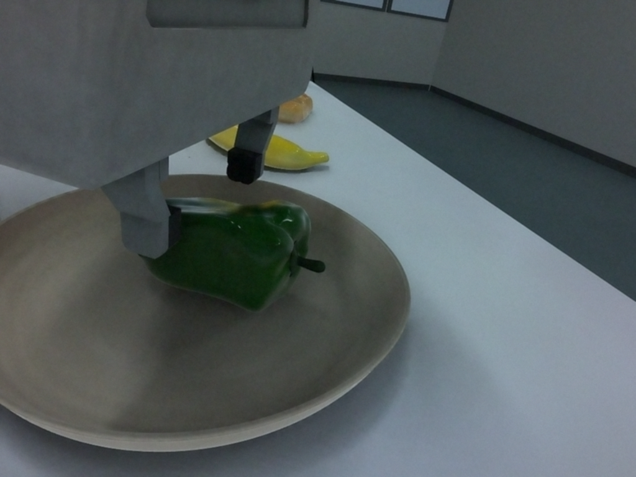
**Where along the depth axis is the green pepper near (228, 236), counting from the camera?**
About 183mm.

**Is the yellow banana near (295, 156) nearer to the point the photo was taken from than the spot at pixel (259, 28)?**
No.

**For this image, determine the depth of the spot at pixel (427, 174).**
About 496mm.

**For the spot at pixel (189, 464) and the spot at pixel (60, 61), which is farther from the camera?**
The spot at pixel (189, 464).

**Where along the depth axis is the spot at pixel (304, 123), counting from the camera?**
About 620mm.

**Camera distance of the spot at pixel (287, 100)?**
About 236mm.

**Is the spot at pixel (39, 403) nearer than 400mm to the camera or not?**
Yes.

